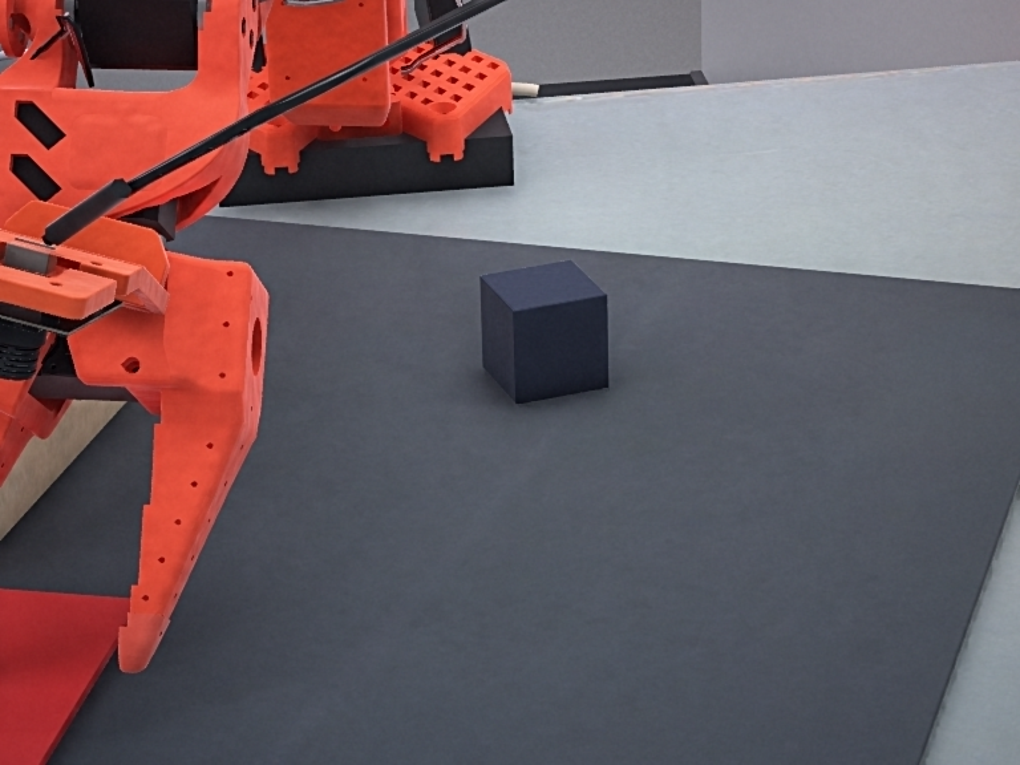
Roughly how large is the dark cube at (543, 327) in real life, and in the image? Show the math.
Actual span ≈ 4.1 cm
Edges: (533, 265), (556, 397)
Span in the image = √((556 - 533)² + (397 - 265)²) = 134 px
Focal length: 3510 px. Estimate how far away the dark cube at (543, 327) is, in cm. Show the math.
Depth = focal length × actual span / span in the image = 3510 × 4.1 / 134 = 107.4 cm
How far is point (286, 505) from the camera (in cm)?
96.8
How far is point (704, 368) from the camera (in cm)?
104.2
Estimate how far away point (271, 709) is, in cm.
86.7
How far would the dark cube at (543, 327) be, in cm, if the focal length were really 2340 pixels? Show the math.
Depth = focal length × actual span / span in the image = 2340 × 4.1 / 134 = 71.6 cm
